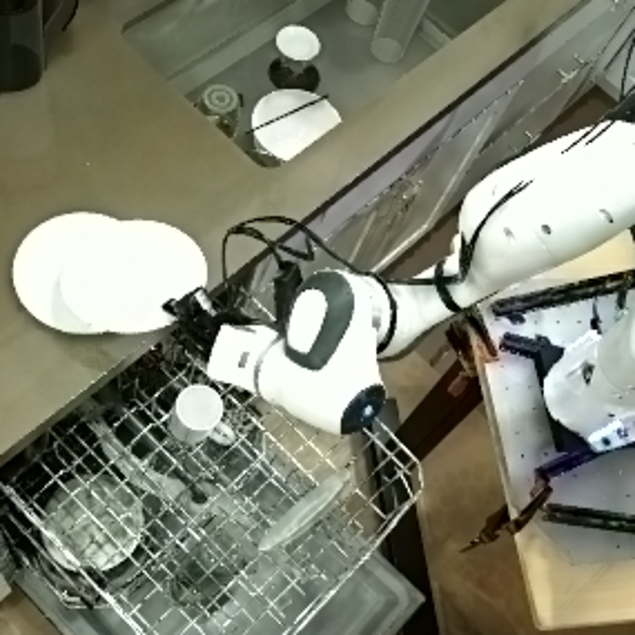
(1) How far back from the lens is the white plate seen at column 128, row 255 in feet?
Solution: About 4.0 ft
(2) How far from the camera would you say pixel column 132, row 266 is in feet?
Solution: About 4.0 ft
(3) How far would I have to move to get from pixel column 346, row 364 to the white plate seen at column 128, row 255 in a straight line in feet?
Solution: About 1.4 ft
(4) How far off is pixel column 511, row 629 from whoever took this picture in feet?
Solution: About 6.9 ft
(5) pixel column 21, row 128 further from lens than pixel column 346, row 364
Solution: Yep
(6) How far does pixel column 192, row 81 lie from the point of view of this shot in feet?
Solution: About 5.8 ft
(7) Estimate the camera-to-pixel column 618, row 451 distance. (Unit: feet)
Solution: About 4.7 ft
